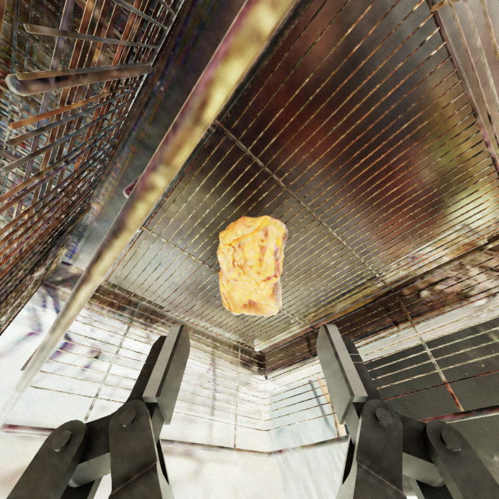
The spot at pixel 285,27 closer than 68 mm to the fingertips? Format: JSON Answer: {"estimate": false}
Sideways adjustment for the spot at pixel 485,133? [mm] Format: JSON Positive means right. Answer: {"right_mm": 140}
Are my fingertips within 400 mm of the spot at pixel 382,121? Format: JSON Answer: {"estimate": true}
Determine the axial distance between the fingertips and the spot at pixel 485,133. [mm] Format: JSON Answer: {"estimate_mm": 65}
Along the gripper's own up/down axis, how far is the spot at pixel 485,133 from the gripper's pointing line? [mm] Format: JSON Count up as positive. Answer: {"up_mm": 97}
